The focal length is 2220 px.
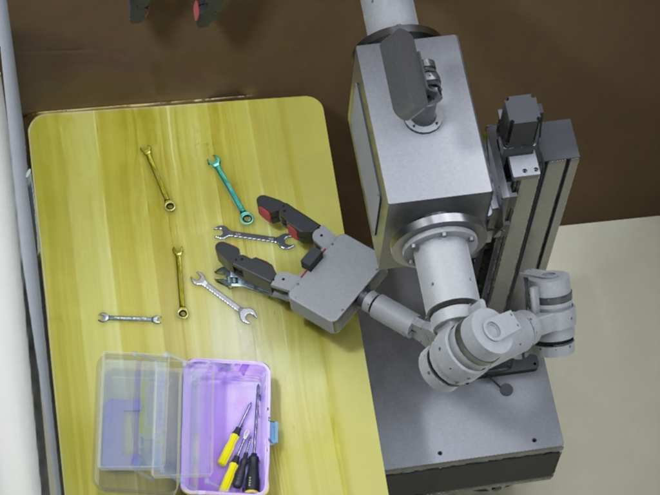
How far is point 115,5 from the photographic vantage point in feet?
13.813

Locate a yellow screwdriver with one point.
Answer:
(230, 475)

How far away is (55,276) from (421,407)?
2.681ft

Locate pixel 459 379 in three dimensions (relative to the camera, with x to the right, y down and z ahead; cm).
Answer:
(21.4, 21.8, 368.0)

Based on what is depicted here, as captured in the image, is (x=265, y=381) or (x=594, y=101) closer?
(x=265, y=381)

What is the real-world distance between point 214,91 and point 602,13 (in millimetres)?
799

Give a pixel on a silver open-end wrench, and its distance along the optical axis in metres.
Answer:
(249, 311), 4.298 metres

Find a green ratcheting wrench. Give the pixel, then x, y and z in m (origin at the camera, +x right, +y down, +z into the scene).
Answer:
(238, 206), at (-0.181, -0.081, 4.406)

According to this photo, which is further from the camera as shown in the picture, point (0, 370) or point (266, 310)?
point (266, 310)

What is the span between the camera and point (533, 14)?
14.597 feet

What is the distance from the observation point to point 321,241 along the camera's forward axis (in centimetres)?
426.5

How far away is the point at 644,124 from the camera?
4909mm

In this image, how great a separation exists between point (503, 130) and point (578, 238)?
4.673 feet

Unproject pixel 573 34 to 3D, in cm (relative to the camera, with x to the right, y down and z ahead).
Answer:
(49.6, -43.4, 453.7)

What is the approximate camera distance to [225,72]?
4.473m

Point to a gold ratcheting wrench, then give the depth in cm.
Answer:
[177,252], 435.0 cm

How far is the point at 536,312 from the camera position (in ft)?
12.839

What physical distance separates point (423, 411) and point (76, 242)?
0.804 meters

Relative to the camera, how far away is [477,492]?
16.238ft

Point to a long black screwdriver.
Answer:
[250,483]

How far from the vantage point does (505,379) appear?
4.626 metres
